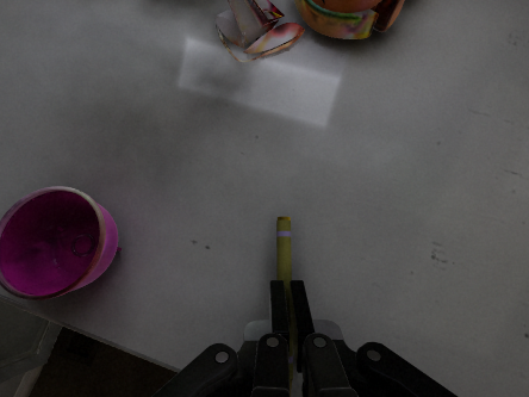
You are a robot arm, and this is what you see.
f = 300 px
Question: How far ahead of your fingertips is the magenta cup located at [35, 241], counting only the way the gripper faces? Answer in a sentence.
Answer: The along-axis distance from the fingertips to the magenta cup located at [35, 241] works out to 2.4 cm.

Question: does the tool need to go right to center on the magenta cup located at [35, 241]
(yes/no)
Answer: no

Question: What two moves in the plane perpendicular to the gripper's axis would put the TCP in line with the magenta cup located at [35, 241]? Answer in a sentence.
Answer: The in-plane displacement from the gripper axis to the magenta cup located at [35, 241] amounts to 14.8 cm to the left and 2.1 cm up.

